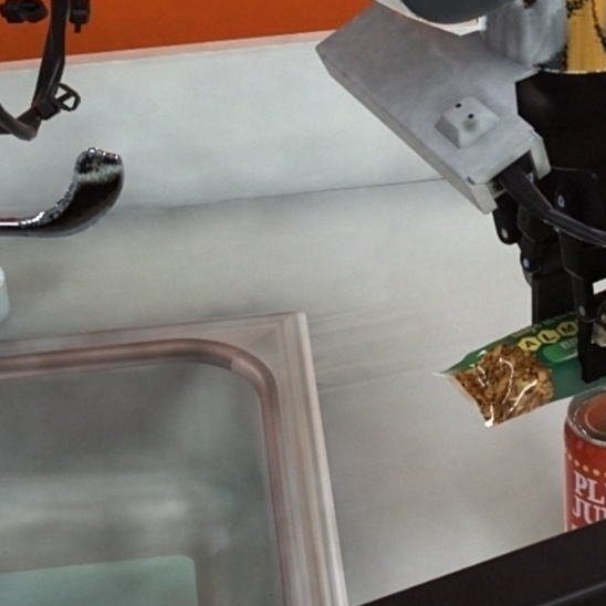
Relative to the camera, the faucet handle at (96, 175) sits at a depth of 1.69 meters.
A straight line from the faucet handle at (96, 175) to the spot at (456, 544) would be 0.31 meters long.
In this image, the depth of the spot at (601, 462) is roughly 1.44 meters.
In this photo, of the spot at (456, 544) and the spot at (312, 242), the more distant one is the spot at (312, 242).
